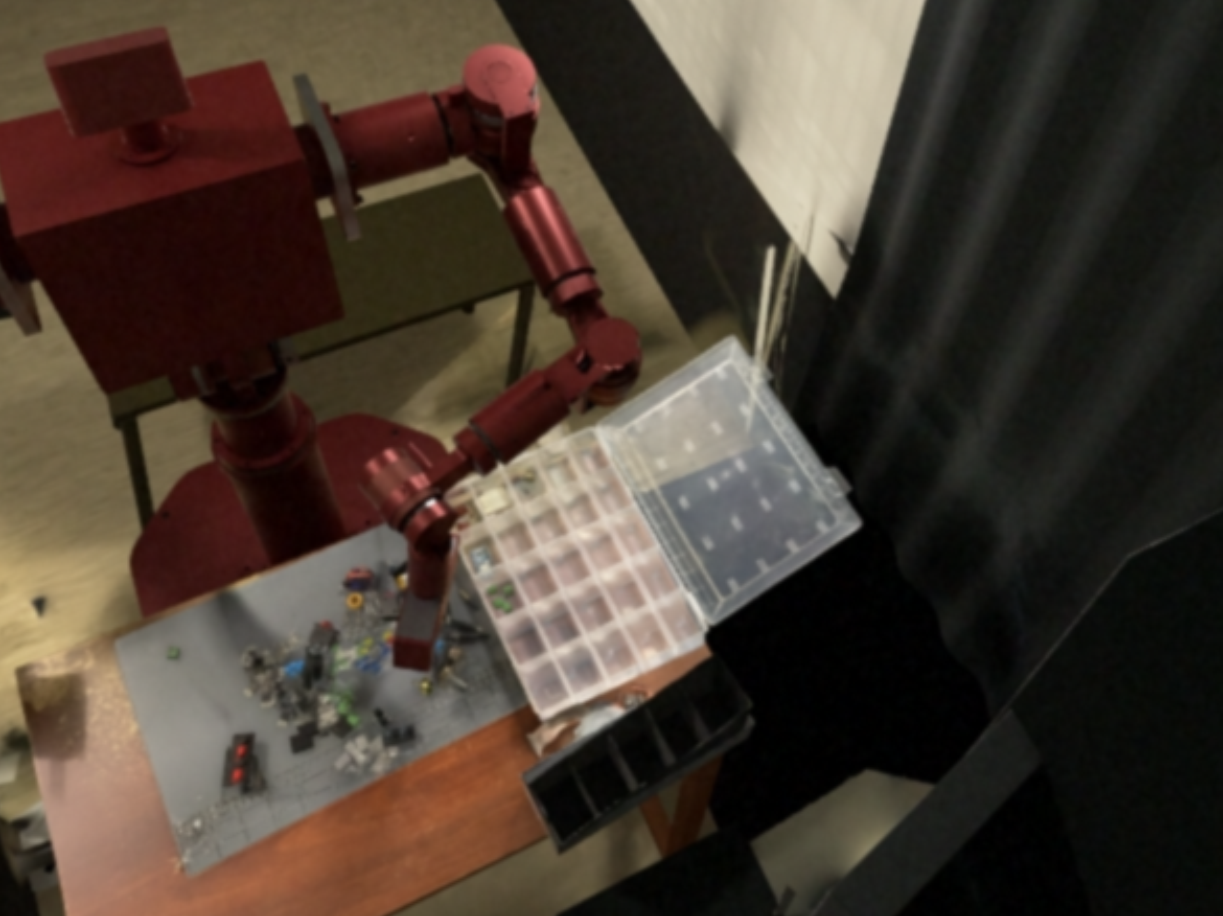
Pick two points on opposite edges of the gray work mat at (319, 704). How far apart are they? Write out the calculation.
Actual size ≈ 30.9 cm
Edges: (261, 577), (359, 789)
Apparent size = √((359 - 261)² + (789 - 577)²) = 234 px
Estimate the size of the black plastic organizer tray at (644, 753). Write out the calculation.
Actual size ≈ 27.9 cm
Edges: (538, 815), (742, 688)
Apparent size = √((742 - 538)² + (815 - 688)²) = 240 px
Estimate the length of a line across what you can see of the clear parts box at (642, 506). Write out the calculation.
Actual size ≈ 33.6 cm
Edges: (597, 422), (708, 628)
Apparent size = √((708 - 597)² + (628 - 422)²) = 234 px
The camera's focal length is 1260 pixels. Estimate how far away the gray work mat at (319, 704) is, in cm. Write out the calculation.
Distance = focal length · actual size / apparent size = 1260 · 30.9 / 234 = 166.4 cm
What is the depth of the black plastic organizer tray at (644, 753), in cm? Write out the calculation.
Distance = focal length · actual size / apparent size = 1260 · 27.9 / 240 = 146.5 cm
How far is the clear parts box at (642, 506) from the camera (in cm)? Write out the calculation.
Distance = focal length · actual size / apparent size = 1260 · 33.6 / 234 = 180.9 cm
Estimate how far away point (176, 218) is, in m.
1.329
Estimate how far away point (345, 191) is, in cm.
142.1
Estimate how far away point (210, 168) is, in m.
1.327
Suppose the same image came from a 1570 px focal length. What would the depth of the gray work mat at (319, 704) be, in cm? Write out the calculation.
Distance = focal length · actual size / apparent size = 1570 · 30.9 / 234 = 207.3 cm
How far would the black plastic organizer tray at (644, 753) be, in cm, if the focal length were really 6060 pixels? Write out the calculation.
Distance = focal length · actual size / apparent size = 6060 · 27.9 / 240 = 704.5 cm
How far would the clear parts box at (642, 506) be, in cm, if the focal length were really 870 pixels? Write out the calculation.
Distance = focal length · actual size / apparent size = 870 · 33.6 / 234 = 124.9 cm
